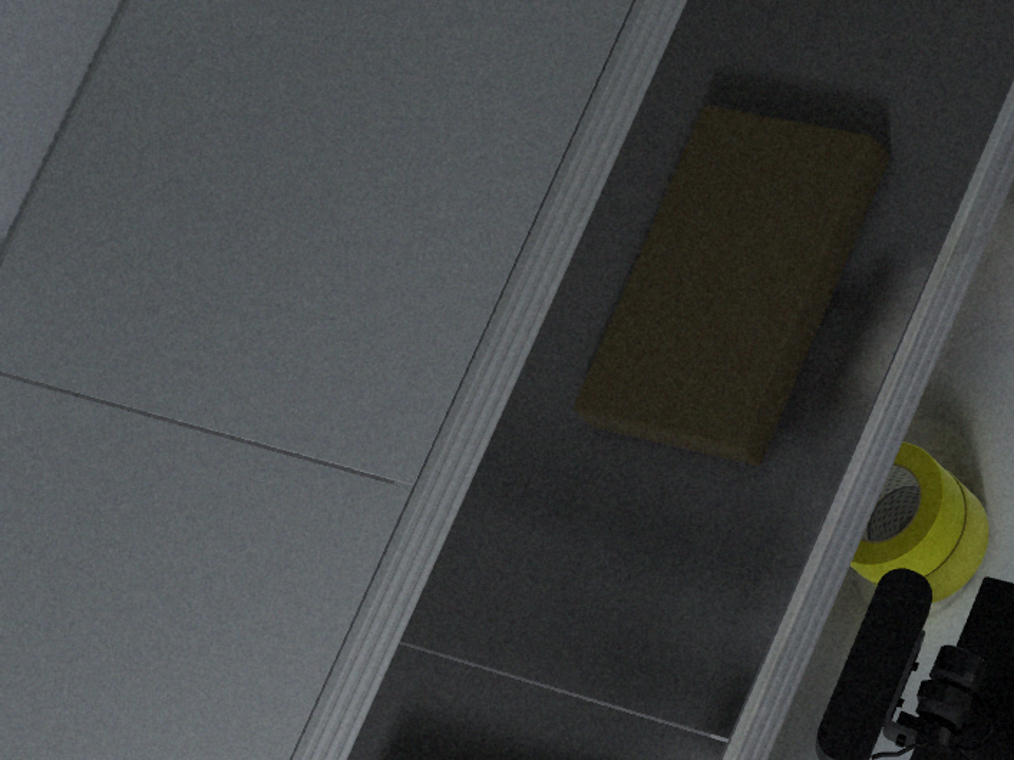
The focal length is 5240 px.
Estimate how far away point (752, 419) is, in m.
4.398
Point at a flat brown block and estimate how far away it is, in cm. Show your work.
Pixel: (745, 181)
Opposite edges: (663, 444), (799, 122)
Size in pixels = √((799 - 663)² + (444 - 122)²) = 350 px
Physical size ≈ 30.7 cm
Distance = focal length · physical size / size in pixels = 5240 · 30.7 / 350 = 459.6 cm
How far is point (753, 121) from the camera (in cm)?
453.7
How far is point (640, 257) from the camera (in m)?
4.529
